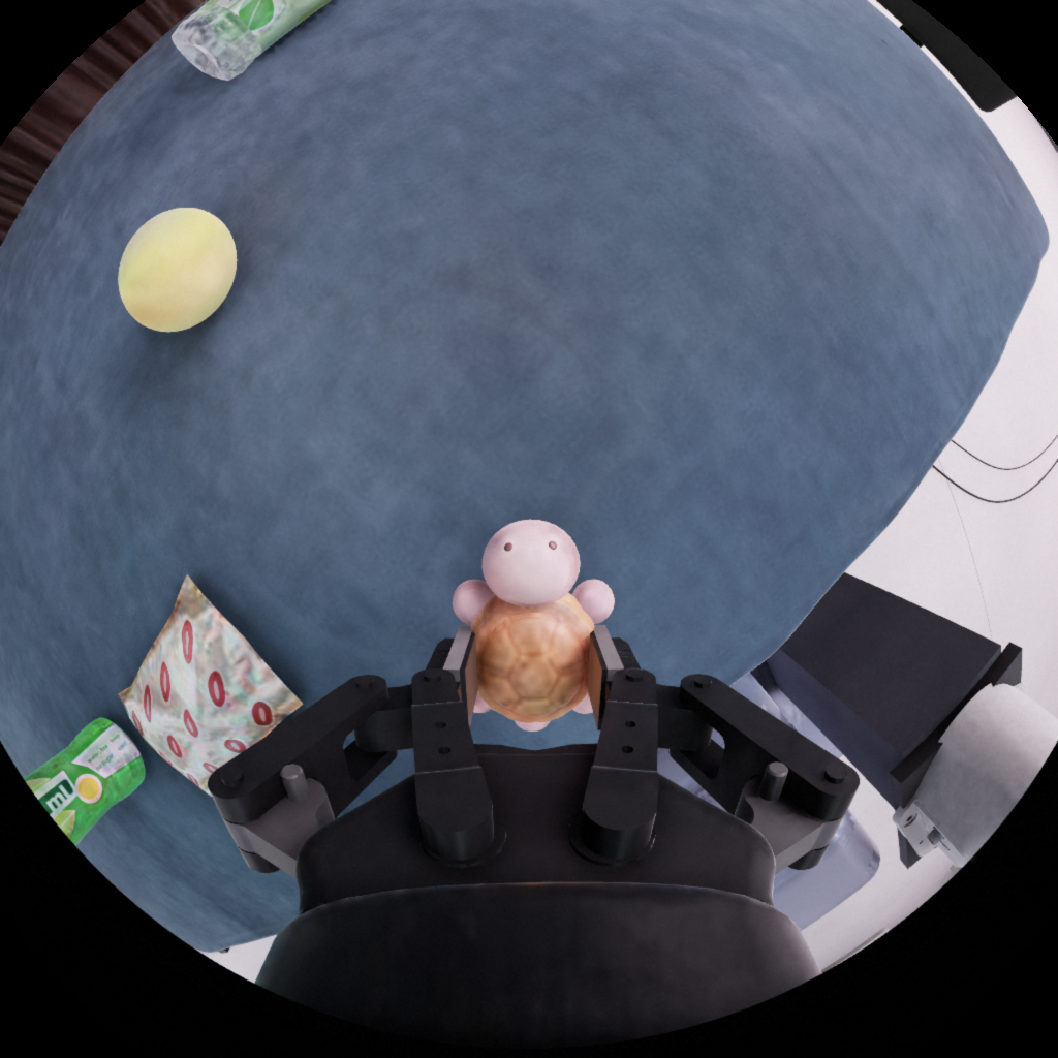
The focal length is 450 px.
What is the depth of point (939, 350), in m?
0.18
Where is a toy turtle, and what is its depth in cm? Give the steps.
Position in the image: (519, 621)
Edge pixels: (453, 609), (589, 636)
Size in pixels = √((589 - 453)² + (636 - 609)²) = 139 px
Physical size ≈ 4.9 cm
Distance from the camera = focal length · physical size / size in pixels = 450 · 4.9 / 139 = 15.9 cm
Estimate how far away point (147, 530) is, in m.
0.20
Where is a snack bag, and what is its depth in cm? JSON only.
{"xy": [197, 691], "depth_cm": 19.0}
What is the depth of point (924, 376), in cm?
18.9
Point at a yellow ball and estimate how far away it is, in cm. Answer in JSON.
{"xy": [193, 266], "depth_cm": 13.3}
